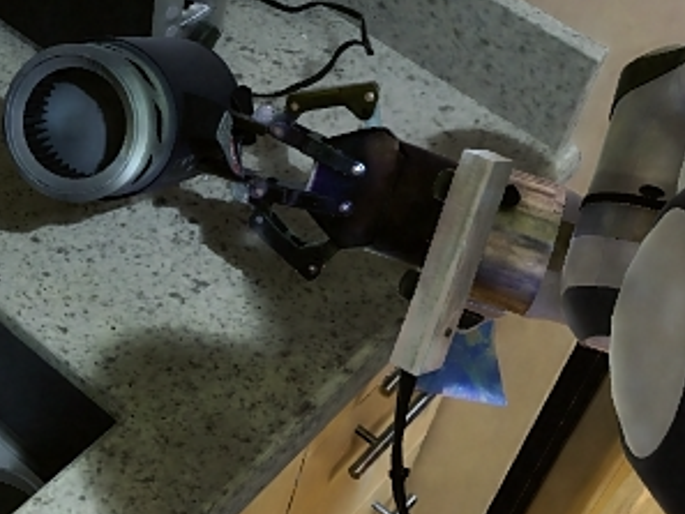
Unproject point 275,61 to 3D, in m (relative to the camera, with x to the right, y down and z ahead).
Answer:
(-0.057, -0.166, 1.073)

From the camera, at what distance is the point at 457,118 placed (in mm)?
1068

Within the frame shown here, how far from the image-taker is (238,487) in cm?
81.0

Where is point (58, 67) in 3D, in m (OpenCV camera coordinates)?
(-0.169, -0.113, 0.746)

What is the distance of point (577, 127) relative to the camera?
1062 mm

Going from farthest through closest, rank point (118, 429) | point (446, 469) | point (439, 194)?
point (446, 469), point (118, 429), point (439, 194)

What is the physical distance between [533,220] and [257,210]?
7.02 inches

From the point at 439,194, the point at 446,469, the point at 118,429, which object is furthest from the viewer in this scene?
the point at 446,469

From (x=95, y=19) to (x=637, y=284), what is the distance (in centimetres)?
70.2

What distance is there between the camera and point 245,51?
107.4 centimetres

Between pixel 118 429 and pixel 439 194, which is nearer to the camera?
pixel 439 194

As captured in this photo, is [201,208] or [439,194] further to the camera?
[201,208]

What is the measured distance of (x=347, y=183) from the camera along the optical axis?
0.823m

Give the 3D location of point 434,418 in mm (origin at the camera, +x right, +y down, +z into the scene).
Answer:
(99, 174, 1405)

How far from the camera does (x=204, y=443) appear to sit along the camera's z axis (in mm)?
822

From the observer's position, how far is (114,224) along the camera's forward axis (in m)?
0.925

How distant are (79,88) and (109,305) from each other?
6.65 inches

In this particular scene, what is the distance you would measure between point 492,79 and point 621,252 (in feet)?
1.266

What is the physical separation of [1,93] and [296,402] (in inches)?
13.98

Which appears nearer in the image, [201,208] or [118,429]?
[118,429]

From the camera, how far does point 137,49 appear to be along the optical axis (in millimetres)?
781

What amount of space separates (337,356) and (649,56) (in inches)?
11.73

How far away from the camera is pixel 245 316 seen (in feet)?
2.932
